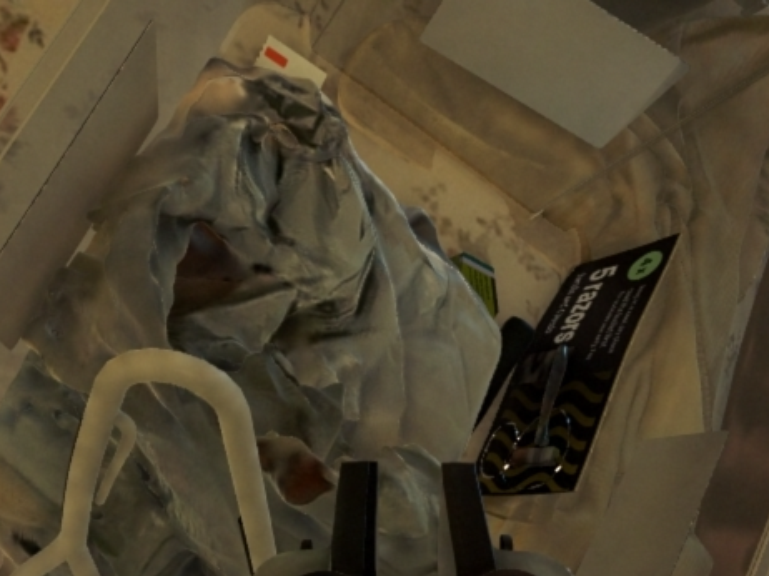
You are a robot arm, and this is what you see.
[request] If the end effector travels 300 mm straight along where it's pointed, does it stop short of the white hanger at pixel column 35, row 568? True or false?
[reply] false
[request] If the end effector travels 200 mm straight along where it's pointed, does it stop short of pixel column 270, row 120? True or false?
[reply] true
[request] If the end effector travels 430 mm straight along where it's pointed, does it stop short of pixel column 128, row 501? True or false?
[reply] false
[request] Horizontal and vertical move so the jaws point at the white hanger?
[reply] About 139 mm to the left and 112 mm down.
[request] I'm trying to aim at pixel column 270, row 120 — tell me the sideways and up/down shift.
[reply] About 69 mm to the left and 26 mm up.
[request] Left or right of the claw is pixel column 128, row 501?
[reply] Looks like left.
